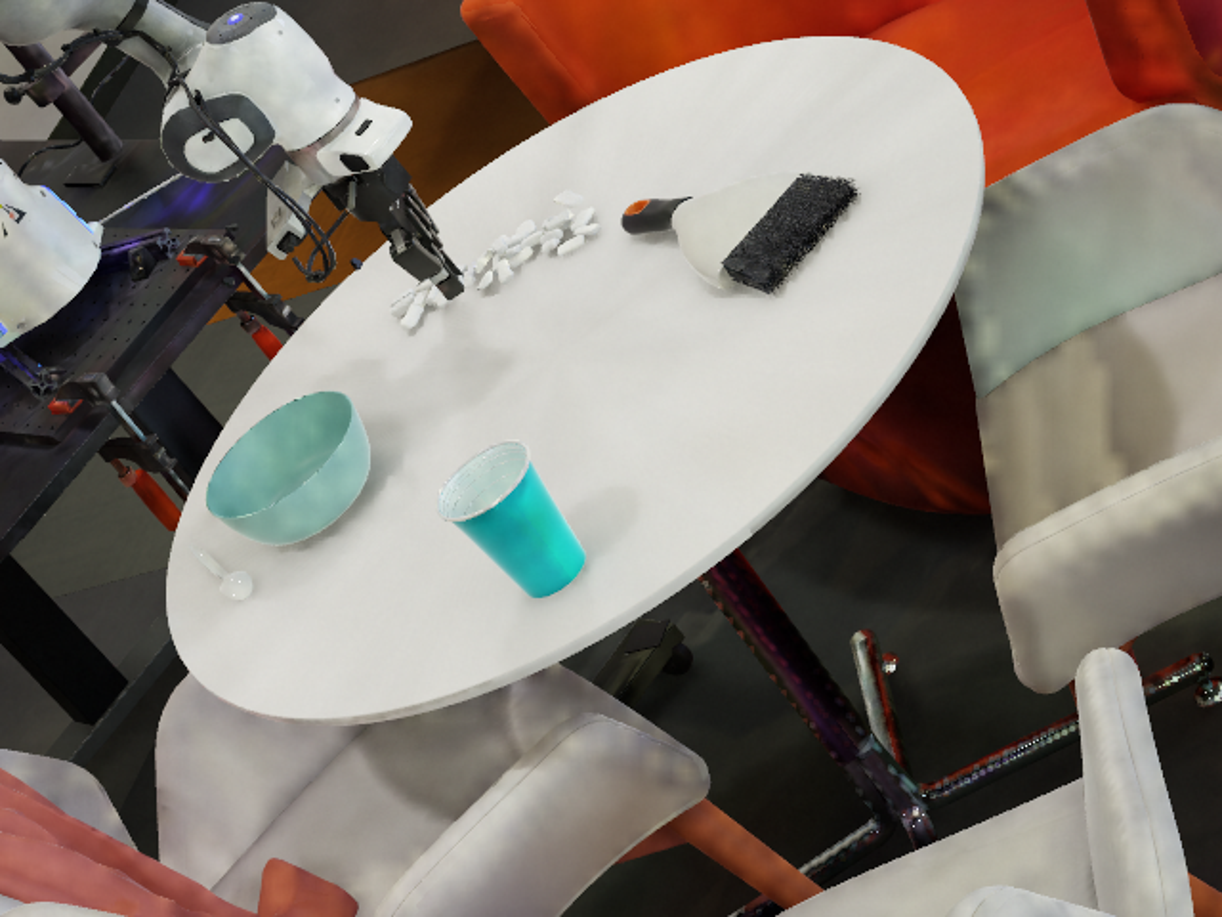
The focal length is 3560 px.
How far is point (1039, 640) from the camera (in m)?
3.10
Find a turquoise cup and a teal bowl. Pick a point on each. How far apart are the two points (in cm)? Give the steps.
Turquoise cup: at (472, 501), depth ≈ 308.9 cm
Teal bowl: at (317, 480), depth ≈ 332.7 cm
Difference in the image plane ≈ 16.3 cm
Depth difference = 332.7 - 308.9 = 23.8 cm
Total distance = sqrt(difference in the image plane^2 + depth difference^2) = sqrt(16.3^2 + 23.8^2) = 28.8 cm
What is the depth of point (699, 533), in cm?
302.5
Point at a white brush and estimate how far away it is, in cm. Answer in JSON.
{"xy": [753, 228], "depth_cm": 330.3}
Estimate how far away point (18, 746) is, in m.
5.03
